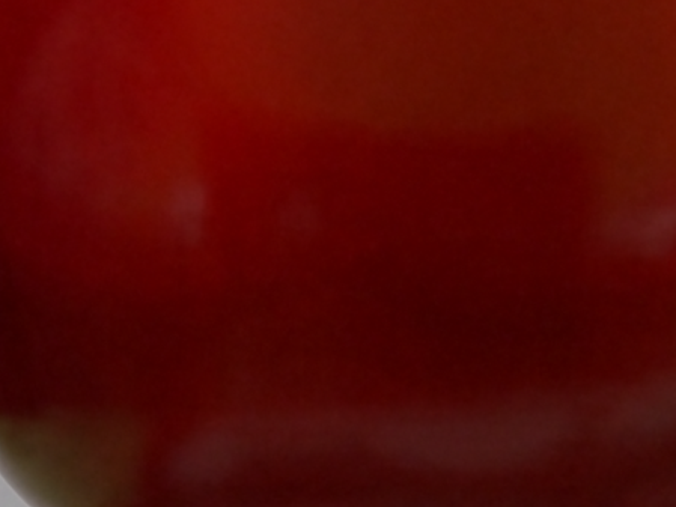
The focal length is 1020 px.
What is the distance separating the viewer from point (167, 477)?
57mm

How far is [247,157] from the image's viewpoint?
5.1cm

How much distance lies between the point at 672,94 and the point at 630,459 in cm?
2.0

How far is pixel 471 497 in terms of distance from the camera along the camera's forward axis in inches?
2.29

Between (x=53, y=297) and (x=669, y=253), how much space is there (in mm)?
31

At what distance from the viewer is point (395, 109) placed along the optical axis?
0.05 meters

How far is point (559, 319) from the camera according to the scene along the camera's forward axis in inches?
2.05

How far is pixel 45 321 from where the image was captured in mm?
55

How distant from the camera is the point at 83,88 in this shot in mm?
52

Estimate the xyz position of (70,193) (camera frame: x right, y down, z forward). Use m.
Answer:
(-0.013, -0.003, 0.053)

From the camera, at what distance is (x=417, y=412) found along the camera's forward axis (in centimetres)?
5.6

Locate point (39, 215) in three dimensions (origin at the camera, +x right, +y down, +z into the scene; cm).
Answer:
(-1.5, -0.2, 5.3)

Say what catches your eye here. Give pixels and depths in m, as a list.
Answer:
- red pepper (262, 256): 0.052 m
